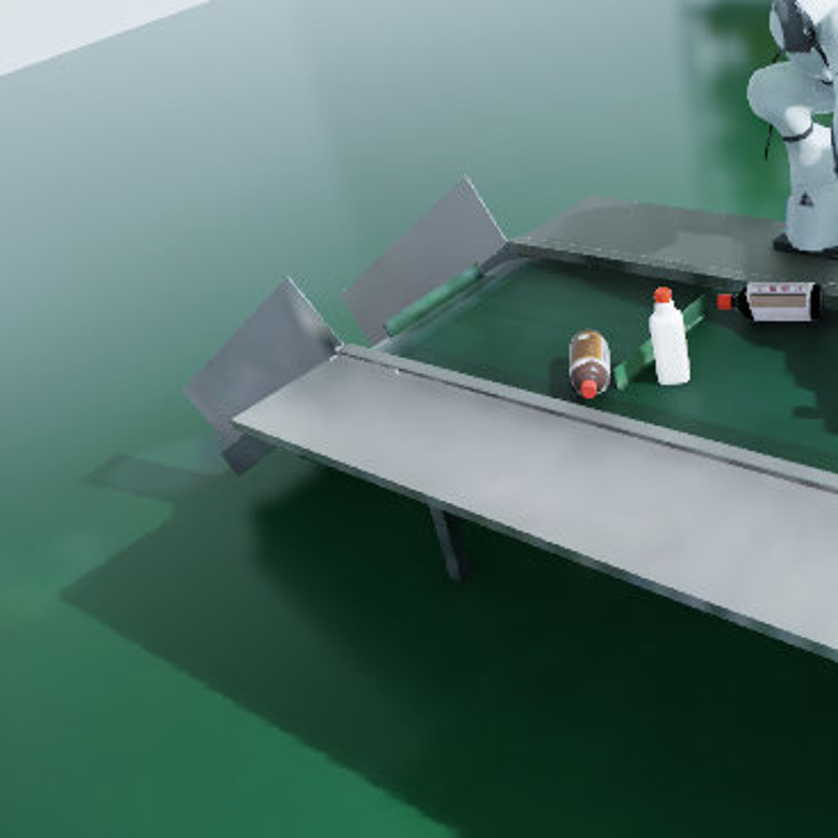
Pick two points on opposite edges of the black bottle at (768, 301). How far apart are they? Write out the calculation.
True span ≈ 18.1 cm
Edge pixels: (731, 301), (823, 301)
Apparent span = 823 − 731 = 92 px
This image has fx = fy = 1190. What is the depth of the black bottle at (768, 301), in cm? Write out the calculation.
Depth = focal length × true span ÷ apparent span = 1190 × 18.1 ÷ 92 = 234.1 cm
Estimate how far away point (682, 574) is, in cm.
172.7
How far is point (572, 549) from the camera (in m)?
1.816
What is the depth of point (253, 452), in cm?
298.3
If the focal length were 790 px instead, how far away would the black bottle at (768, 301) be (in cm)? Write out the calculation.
Depth = focal length × true span ÷ apparent span = 790 × 18.1 ÷ 92 = 155.4 cm
